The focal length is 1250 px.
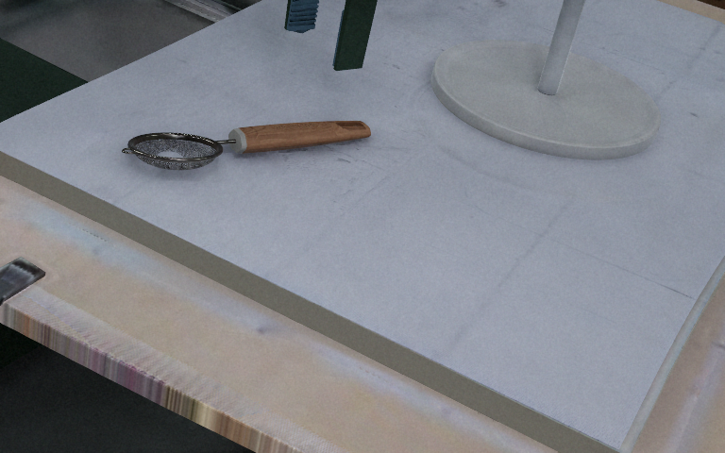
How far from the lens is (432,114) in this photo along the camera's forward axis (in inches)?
42.09

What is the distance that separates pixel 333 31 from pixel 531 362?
0.494 meters

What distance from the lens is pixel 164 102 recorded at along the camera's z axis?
999mm

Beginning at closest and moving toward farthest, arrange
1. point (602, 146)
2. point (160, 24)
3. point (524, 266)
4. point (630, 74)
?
point (524, 266) → point (602, 146) → point (630, 74) → point (160, 24)

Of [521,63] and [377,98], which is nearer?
[377,98]

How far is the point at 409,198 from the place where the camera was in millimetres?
939

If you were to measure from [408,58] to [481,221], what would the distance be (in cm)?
27.9

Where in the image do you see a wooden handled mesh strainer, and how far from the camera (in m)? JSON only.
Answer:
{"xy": [246, 138], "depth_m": 0.935}

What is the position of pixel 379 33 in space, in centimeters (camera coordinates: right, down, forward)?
(1.6, -18.4, 119.9)

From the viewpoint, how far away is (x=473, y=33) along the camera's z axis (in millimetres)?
1244

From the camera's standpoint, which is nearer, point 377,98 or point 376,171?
point 376,171

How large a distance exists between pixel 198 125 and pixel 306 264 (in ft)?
0.637

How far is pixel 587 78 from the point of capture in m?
1.170

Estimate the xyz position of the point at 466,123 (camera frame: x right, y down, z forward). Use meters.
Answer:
(0.089, -0.088, 1.066)

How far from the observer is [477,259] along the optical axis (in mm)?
884

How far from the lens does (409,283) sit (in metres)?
0.842

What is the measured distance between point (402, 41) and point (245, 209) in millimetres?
369

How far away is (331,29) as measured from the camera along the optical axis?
3.890ft

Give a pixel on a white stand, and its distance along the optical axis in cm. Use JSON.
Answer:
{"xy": [570, 85], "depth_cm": 114.9}
